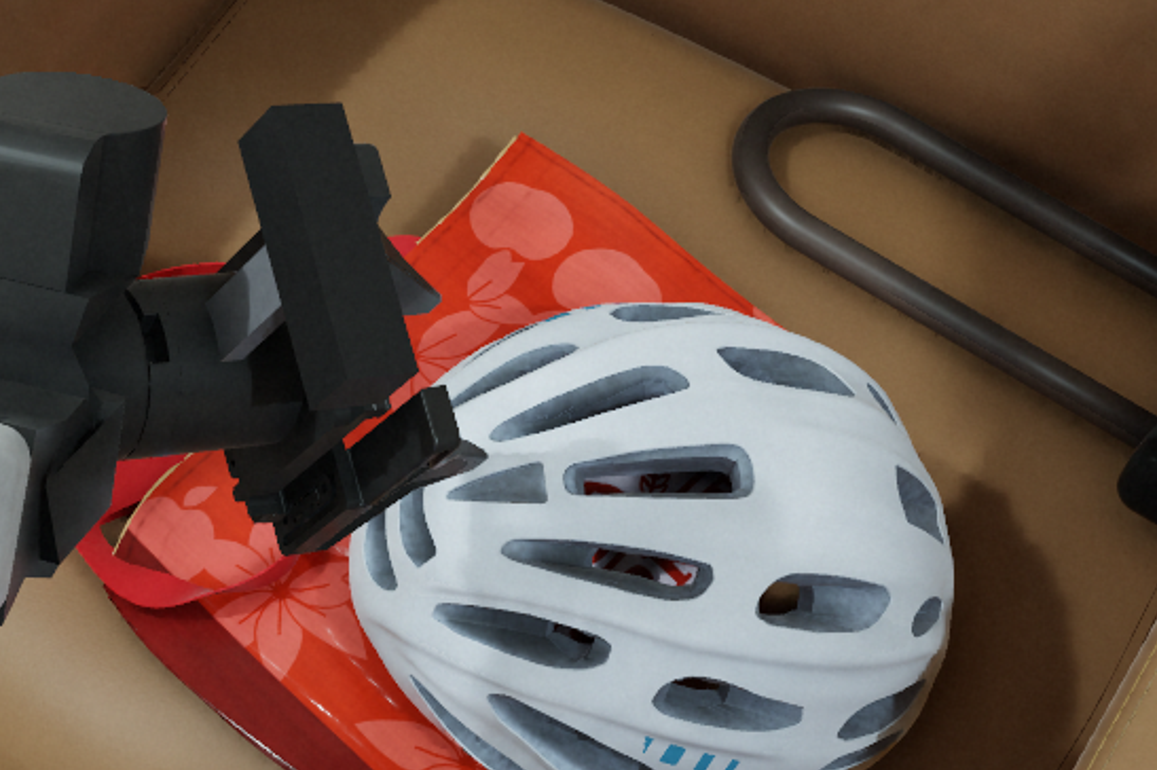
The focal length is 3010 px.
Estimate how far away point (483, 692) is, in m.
1.157
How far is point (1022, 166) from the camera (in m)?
1.457
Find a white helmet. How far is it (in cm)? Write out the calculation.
Pixel: (599, 754)
Opposite edges: (433, 724), (931, 480)
Apparent size = sqrt((931 - 433)**2 + (724 - 480)**2) = 555 px
True size ~ 22.4 cm
Depth = focal length * true size / apparent size = 3010 * 22.4 / 555 = 121.5 cm
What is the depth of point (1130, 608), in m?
1.323
